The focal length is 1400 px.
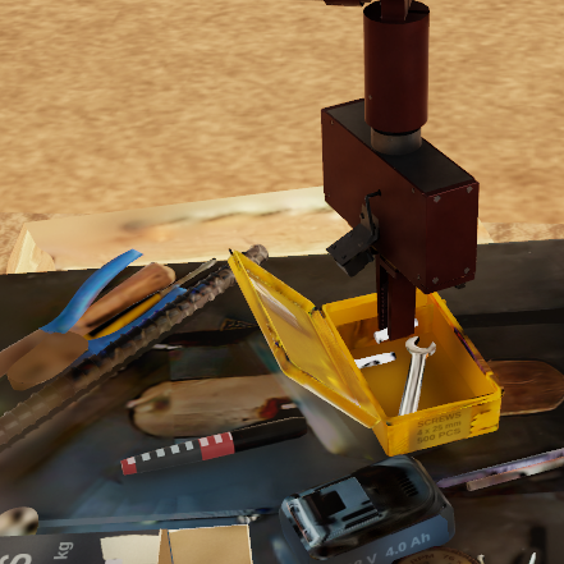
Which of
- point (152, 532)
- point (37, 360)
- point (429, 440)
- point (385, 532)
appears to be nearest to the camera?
point (152, 532)

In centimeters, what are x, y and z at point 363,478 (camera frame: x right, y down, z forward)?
(6.2, 14.9, 105.9)

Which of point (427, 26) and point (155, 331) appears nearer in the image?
point (427, 26)

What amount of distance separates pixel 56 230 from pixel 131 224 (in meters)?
0.125

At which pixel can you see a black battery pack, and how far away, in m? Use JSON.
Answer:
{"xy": [343, 509], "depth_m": 1.024}

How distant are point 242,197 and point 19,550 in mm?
1599

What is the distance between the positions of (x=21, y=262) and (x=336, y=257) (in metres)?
1.444

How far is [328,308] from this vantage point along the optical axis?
49.02 inches

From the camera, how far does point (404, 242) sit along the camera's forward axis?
3.372 ft

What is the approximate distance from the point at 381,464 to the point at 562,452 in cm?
15.4

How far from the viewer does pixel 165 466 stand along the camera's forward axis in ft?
3.708

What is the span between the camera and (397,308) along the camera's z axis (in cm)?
111.0

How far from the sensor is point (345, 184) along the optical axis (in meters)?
1.095

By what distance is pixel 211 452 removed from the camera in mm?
1134

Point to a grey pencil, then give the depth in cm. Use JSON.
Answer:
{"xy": [516, 464], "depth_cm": 110.4}

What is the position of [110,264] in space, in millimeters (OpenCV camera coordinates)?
(-163, -17, 1341)

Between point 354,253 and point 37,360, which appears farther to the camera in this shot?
point 37,360

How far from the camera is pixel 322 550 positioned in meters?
1.004

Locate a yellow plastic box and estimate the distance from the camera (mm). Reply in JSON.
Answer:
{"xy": [321, 353], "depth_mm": 1168}

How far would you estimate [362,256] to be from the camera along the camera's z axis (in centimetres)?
107.0
